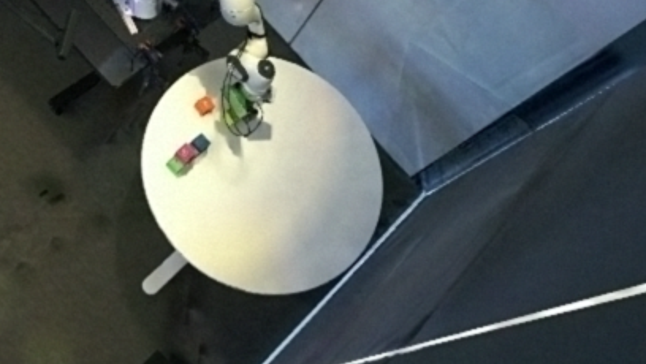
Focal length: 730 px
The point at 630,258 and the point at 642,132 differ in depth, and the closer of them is the point at 630,258.
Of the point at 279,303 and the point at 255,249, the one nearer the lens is the point at 255,249.
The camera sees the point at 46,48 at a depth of 11.3 ft.
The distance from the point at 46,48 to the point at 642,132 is 8.7 ft.
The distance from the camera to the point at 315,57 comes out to 12.7 ft.
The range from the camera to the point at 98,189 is 10.9 ft.
